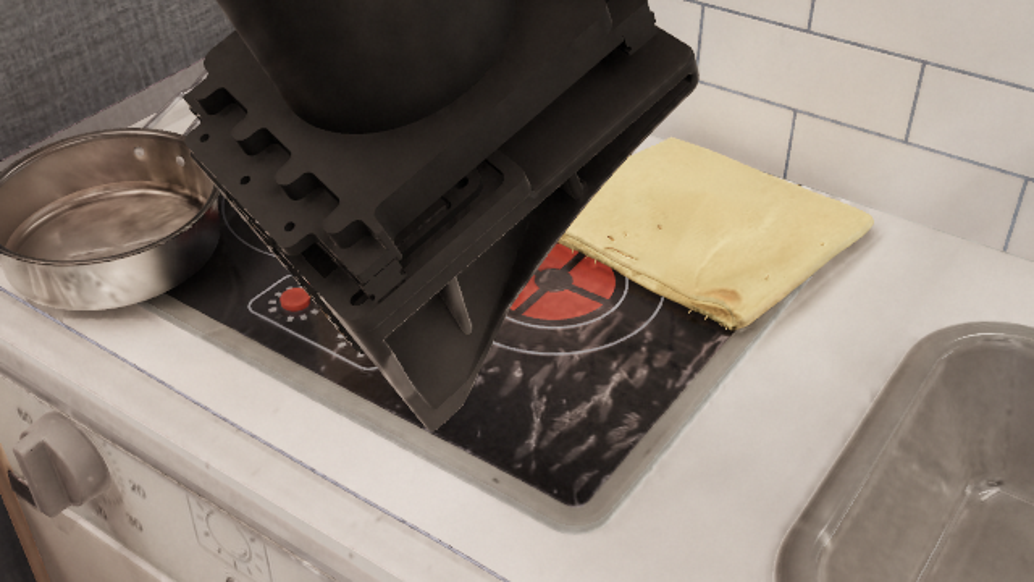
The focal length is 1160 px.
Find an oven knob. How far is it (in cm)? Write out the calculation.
Pixel: (58, 469)
Endpoints: (41, 415), (80, 505)
Size in the image = sqrt((80 - 41)**2 + (505 - 415)**2) = 98 px
Actual size ~ 4.0 cm
Distance from the camera = focal length * actual size / size in the image = 1160 * 4.0 / 98 = 47.3 cm
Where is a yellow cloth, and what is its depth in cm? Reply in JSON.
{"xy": [719, 257], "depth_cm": 46.7}
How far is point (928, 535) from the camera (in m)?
0.43
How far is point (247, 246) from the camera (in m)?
0.49
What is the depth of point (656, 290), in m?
0.46
